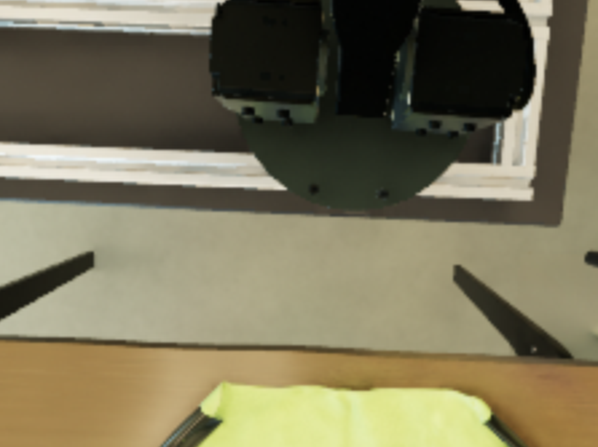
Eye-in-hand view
- What's the z-distance of point (22,298) from the camera? Answer in a sentence.
- It's 33.1 in away.
- What's the z-distance of point (248,199) from the camera? Tell me briefly.
- Looks like 13.4 in.
- Point (22,298) is how far from point (248,199)? Tell me briefly.
- About 25.9 in, straight-line.
- What's farther from the viewpoint: point (89,22) or point (379,111)? Answer in a sentence.
- Point (89,22) is the more distant one.
- i need the depth for point (457,167)
Tell me briefly.
- Roughly 12.2 in.
- Depth of point (20,9) from the viewer? Tell me briefly.
- Maybe 12.5 in.
- How distant is point (194,6) from point (457,167)? Answer in a sentence.
- They're about 7.0 in apart.
